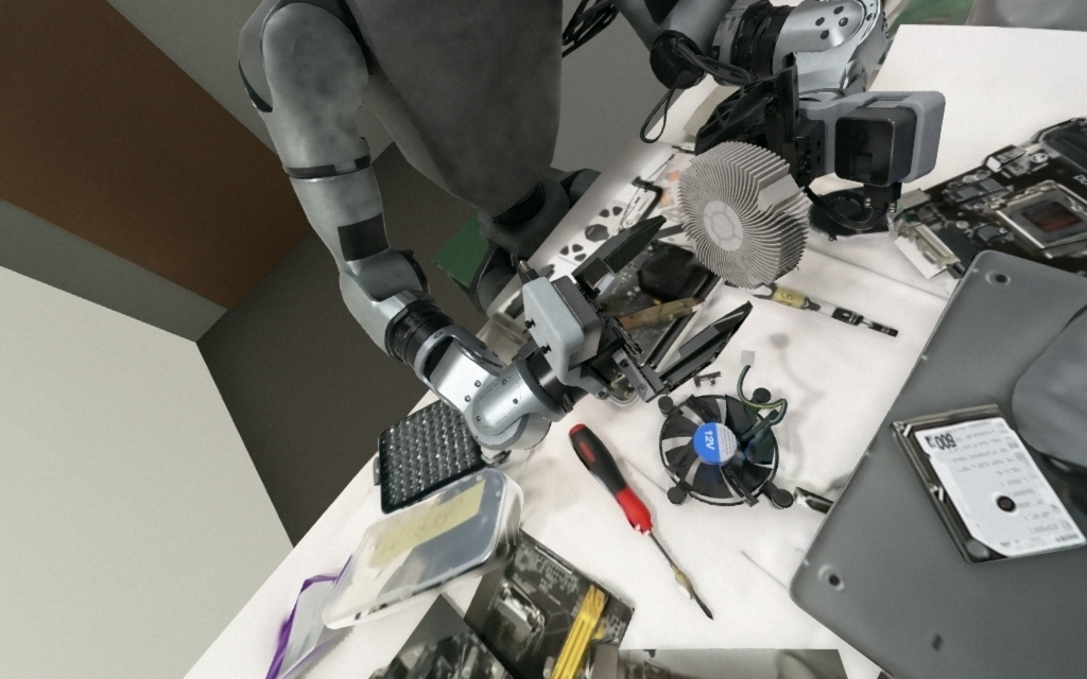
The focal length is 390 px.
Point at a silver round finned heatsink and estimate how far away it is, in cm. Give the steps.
Location: (746, 228)
Opposite edges: (707, 150), (782, 275)
Size in the image = √((782 − 707)² + (275 − 150)²) = 146 px
Physical size ≈ 8.3 cm
Depth = focal length × physical size / size in the image = 390 × 8.3 / 146 = 22.2 cm
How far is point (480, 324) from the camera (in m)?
1.510
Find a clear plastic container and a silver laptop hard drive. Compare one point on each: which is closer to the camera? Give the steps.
Clear plastic container: at (376, 573), depth ≈ 36.9 cm
Silver laptop hard drive: at (964, 493), depth ≈ 27.0 cm
Compare the depths: 27.0 < 36.9
Closer to the camera: silver laptop hard drive
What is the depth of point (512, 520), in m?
0.374
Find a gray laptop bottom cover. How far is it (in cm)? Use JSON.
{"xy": [875, 587], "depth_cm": 27.0}
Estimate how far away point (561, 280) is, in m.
0.228
